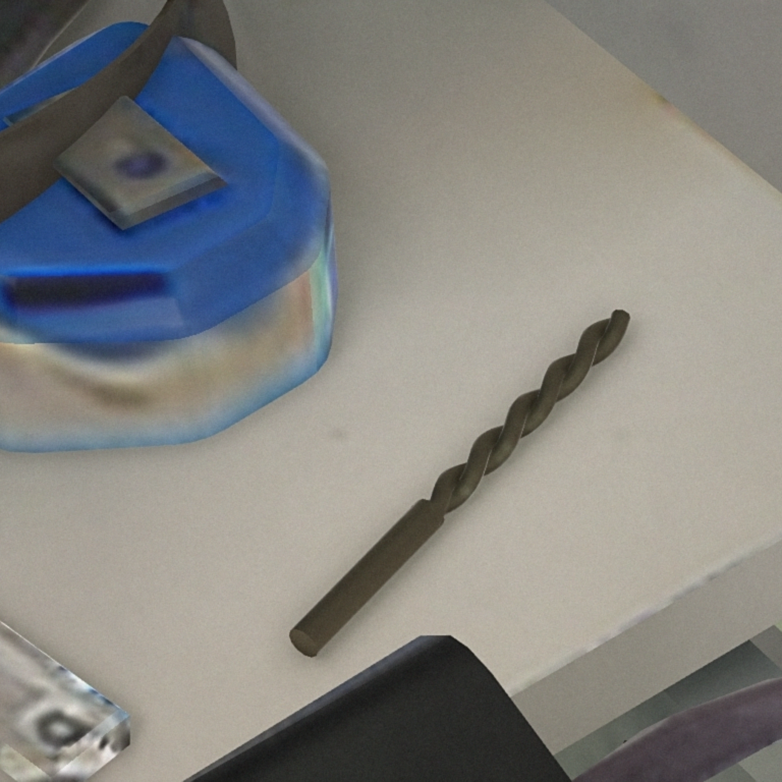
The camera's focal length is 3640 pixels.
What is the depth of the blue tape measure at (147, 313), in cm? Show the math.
Physical span ≈ 4.6 cm
Endpoints: (34, 198), (248, 416)
Span in the image = sqrt((248 - 34)^2 + (416 - 198)^2) = 305 px
Depth = focal length * physical span / span in the image = 3640 * 4.6 / 305 = 54.9 cm
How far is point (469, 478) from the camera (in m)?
0.539
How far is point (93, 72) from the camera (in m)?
0.567
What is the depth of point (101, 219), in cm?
54.6
